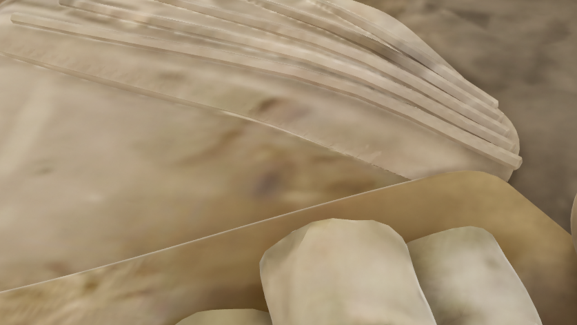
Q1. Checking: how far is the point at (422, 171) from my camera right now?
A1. 13.2 inches

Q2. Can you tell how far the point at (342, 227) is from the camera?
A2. 8.7 inches

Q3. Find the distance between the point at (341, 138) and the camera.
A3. 13.9 inches

